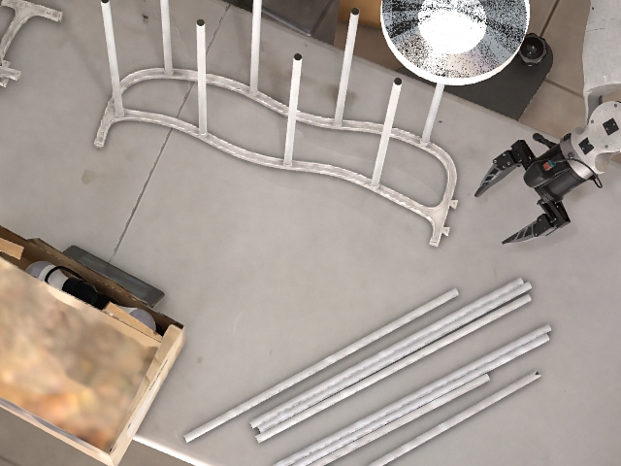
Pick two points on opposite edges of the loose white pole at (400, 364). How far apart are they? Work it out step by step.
True span ≈ 49.3 cm
Opposite edges: (256, 440), (529, 297)
Span in pixels = sqrt((529 - 256)^2 + (440 - 297)^2) = 308 px
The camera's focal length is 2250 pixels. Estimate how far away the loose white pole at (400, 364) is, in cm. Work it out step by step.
Depth = focal length * true span / span in pixels = 2250 * 49.3 / 308 = 360.1 cm
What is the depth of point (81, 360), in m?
3.30
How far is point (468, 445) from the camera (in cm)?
352.8
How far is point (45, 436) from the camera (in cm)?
421.9
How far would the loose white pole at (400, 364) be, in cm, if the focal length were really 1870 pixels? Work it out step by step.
Depth = focal length * true span / span in pixels = 1870 * 49.3 / 308 = 299.3 cm
